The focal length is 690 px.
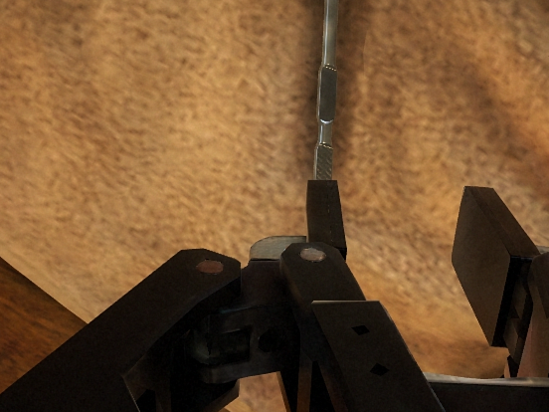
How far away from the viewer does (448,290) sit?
0.839 feet

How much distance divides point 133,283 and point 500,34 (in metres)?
0.161

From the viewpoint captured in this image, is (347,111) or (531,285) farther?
(347,111)

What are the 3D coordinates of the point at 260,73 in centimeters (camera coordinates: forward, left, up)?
(24.2, 0.5, 4.6)

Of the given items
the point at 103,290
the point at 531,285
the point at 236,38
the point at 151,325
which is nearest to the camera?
the point at 151,325

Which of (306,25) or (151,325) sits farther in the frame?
(306,25)

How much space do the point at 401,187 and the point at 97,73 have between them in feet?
0.385

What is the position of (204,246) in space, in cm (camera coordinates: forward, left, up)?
(25.8, 2.6, -1.5)

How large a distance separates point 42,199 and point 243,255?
0.078 meters

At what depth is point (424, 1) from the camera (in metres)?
0.240

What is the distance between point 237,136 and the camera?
9.72 inches

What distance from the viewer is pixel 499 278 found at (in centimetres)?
13.9

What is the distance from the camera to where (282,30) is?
0.793 feet

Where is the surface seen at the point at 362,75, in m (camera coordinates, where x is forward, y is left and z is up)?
(0.245, -0.031, 0.046)

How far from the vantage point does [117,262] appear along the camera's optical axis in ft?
0.871

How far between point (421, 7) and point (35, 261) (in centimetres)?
17.1

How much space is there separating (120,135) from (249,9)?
6.4cm

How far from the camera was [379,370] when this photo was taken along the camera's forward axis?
0.297 feet

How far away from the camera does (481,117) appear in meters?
0.250

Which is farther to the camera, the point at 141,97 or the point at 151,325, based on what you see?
the point at 141,97

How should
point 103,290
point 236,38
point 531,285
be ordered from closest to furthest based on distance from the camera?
point 531,285 < point 236,38 < point 103,290

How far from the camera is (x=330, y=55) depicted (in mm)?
240

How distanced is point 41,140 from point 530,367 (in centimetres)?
19.4
